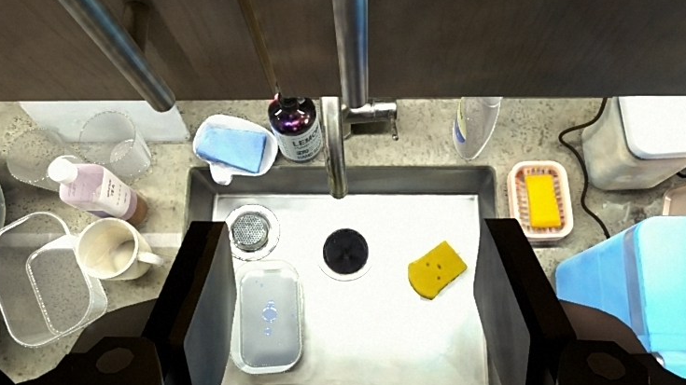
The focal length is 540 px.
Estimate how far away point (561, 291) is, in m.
0.809
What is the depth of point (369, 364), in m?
0.984
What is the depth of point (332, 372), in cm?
98.2
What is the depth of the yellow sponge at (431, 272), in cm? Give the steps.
True size ≈ 10.6 cm
Edges: (412, 288), (455, 252)
Size in pixels = √((455 − 412)² + (288 − 252)²) = 56 px
Distance = focal length × true size / size in pixels = 540 × 10.6 / 56 = 102.2 cm
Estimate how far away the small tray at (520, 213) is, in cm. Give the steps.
True size ≈ 12.9 cm
Edges: (535, 161), (543, 240)
Size in pixels = √((543 − 535)² + (240 − 161)²) = 79 px
Distance = focal length × true size / size in pixels = 540 × 12.9 / 79 = 88.2 cm
